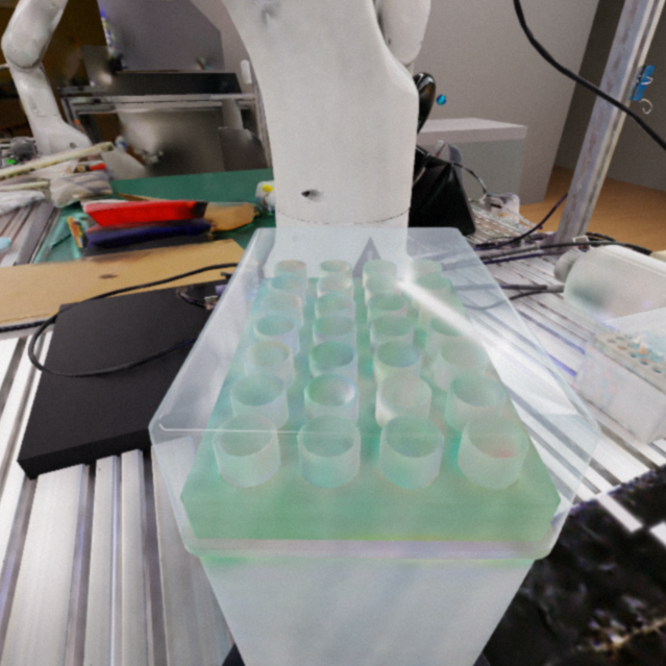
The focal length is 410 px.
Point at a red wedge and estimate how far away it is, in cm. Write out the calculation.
Pixel: (173, 211)
Endpoints: (88, 214), (206, 210)
Span in pixels = sqrt((206 - 88)^2 + (214 - 210)^2) = 118 px
Real span ≈ 22.4 cm
Depth = focal length * real span / span in pixels = 410 * 22.4 / 118 = 77.8 cm
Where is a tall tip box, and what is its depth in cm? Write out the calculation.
Pixel: (318, 500)
Endpoints: (181, 366), (534, 560)
Span in pixels = sqrt((534 - 181)^2 + (560 - 366)^2) = 403 px
Real span ≈ 8.9 cm
Depth = focal length * real span / span in pixels = 410 * 8.9 / 403 = 9.1 cm
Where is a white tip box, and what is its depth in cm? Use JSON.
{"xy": [649, 362], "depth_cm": 31.7}
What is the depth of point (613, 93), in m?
0.523
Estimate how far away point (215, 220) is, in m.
0.869
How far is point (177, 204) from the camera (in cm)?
80.6
